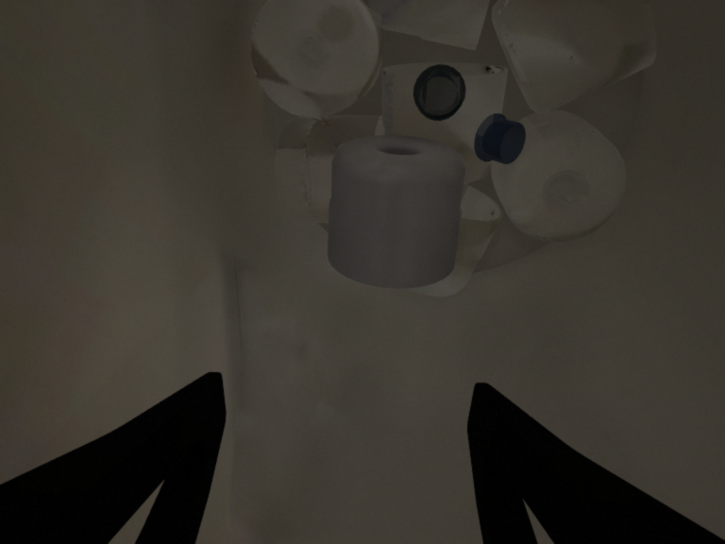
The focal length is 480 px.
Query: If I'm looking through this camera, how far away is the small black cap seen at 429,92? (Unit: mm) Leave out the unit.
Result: 212
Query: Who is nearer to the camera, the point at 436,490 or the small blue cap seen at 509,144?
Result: point at 436,490
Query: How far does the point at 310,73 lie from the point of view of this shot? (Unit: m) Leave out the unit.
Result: 0.228
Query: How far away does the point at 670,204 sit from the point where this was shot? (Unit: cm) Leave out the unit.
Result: 21.3
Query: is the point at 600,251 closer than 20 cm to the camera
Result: No.
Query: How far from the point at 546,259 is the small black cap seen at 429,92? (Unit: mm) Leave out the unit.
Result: 130
